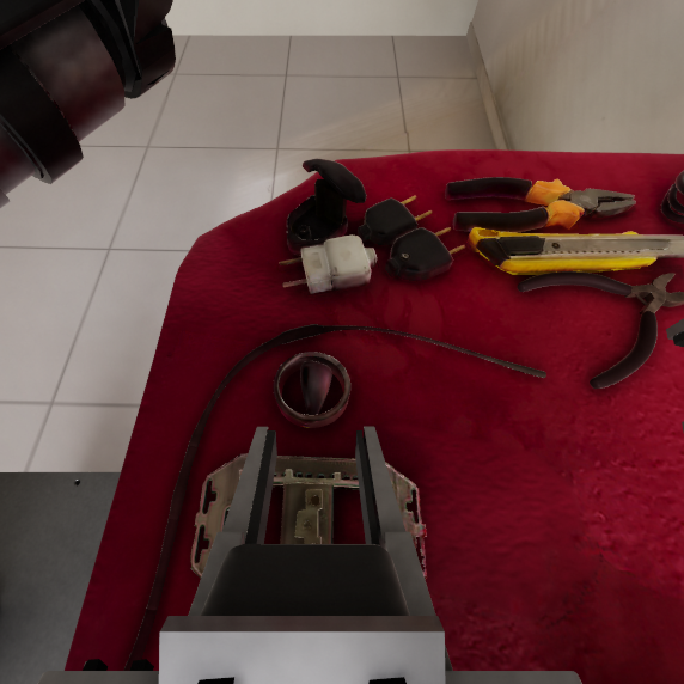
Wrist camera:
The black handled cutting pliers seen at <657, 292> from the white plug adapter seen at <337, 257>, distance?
About 221 mm apart.
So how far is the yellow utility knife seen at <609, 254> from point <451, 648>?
My estimate is 257 mm.
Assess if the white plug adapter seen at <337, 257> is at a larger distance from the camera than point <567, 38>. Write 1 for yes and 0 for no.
0
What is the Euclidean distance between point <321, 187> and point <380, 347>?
Looks like 121 mm.
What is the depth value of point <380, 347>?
Estimated at 250 mm.
